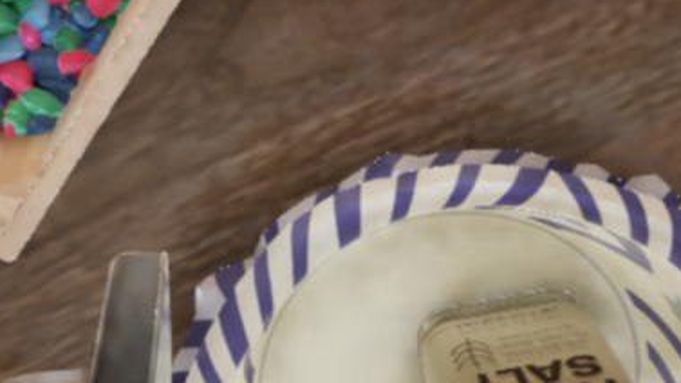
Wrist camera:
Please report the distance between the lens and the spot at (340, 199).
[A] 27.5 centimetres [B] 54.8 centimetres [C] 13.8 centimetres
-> A
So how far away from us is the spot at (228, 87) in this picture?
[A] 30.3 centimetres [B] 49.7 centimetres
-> A
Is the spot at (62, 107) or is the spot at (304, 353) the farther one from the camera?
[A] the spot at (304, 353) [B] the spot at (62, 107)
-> A
